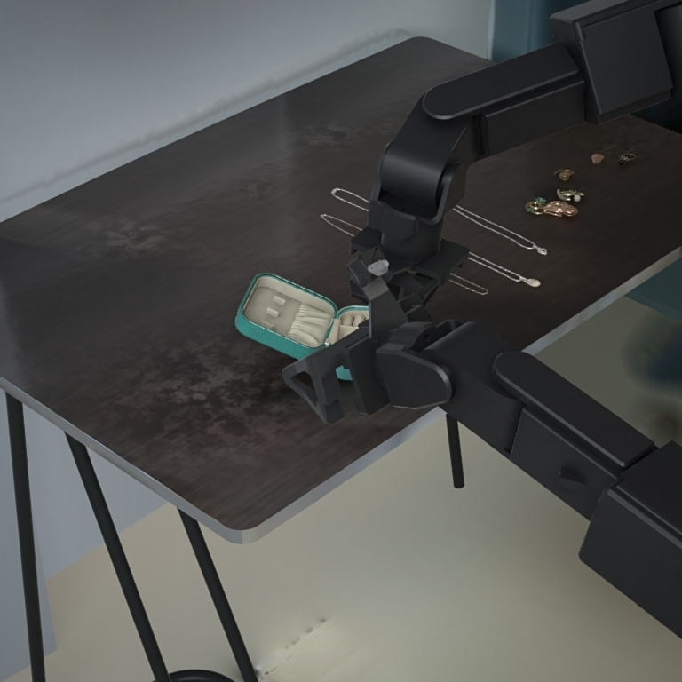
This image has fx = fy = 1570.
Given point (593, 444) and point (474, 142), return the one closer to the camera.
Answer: Point (593, 444)
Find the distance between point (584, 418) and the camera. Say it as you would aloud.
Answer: One hundred twenty-seven centimetres
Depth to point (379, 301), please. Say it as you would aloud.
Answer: One hundred forty centimetres
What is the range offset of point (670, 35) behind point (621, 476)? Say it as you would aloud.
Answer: Twenty-seven centimetres
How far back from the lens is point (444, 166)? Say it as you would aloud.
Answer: One hundred forty-five centimetres
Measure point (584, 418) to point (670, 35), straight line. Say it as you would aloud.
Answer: Forty-three centimetres
